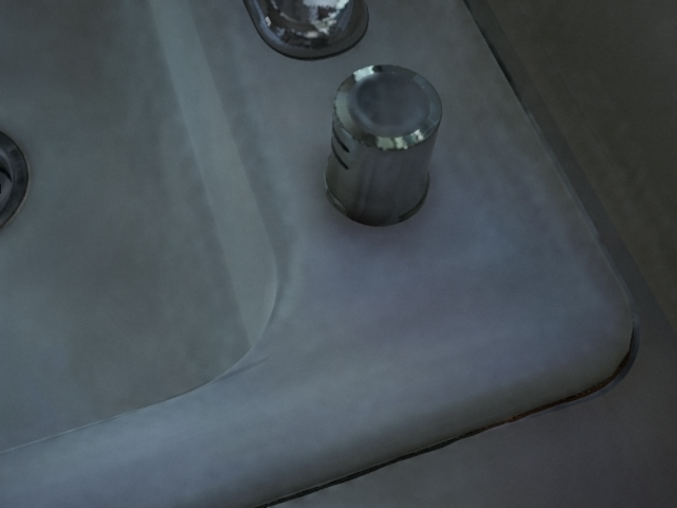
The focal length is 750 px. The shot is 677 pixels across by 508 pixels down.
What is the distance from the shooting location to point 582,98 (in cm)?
36.1

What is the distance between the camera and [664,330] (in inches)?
12.35

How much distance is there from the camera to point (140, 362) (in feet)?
1.600

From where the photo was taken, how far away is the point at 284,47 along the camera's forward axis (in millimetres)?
356

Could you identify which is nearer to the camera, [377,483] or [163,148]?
[377,483]

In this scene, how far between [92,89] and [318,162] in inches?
12.82

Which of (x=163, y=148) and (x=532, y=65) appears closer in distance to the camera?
(x=532, y=65)

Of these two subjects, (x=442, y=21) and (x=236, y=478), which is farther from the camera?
(x=442, y=21)

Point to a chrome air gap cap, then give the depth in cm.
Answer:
[399, 106], 28.0 cm

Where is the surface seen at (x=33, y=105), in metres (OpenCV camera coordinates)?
(-0.236, -0.115, 0.580)

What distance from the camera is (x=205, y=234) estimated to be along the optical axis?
499mm

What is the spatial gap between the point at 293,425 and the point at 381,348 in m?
0.045

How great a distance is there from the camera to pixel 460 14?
374mm

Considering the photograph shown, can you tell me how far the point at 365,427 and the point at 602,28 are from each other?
0.685 ft

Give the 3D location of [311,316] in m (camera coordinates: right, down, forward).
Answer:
(-0.011, 0.025, 0.298)

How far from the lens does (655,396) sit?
0.300m

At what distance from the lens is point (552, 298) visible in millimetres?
299
